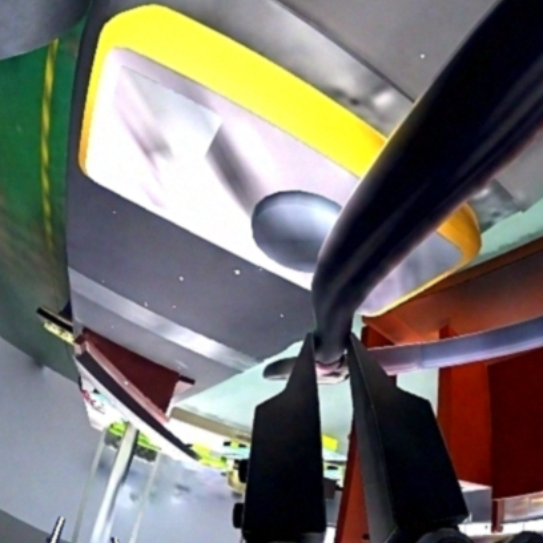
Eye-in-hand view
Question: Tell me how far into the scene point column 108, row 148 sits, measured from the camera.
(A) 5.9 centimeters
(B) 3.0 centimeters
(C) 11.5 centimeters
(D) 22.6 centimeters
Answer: (C)

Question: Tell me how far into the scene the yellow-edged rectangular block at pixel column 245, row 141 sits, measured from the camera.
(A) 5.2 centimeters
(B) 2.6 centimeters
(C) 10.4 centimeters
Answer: (C)

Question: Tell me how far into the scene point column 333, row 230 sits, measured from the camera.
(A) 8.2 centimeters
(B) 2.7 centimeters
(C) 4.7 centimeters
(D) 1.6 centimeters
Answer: (C)

